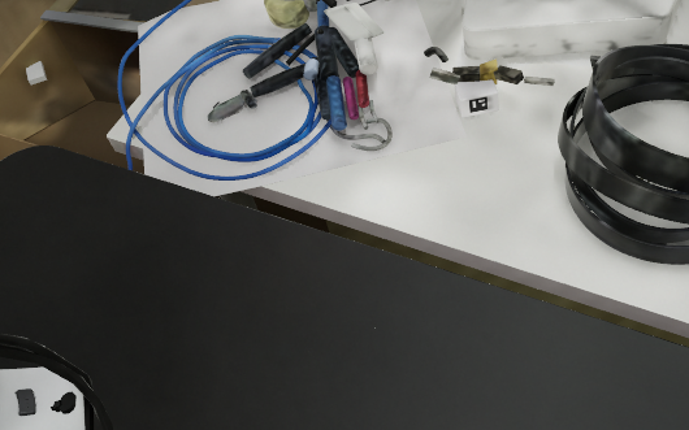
the black coiled band at (641, 202) camera range (centimetres): 72
depth at the point at (456, 224) (centimetres): 82
depth separation the point at (27, 412) to the point at (506, 124) (centimetres): 40
farther from camera (the point at (43, 405) vs the point at (143, 268)): point at (143, 268)
the black coiled band at (641, 202) / the point at (442, 333) distance (centimetres): 20
the point at (82, 285) distance to camera (centimetres): 82
distance from camera to the point at (442, 333) (centimetres): 72
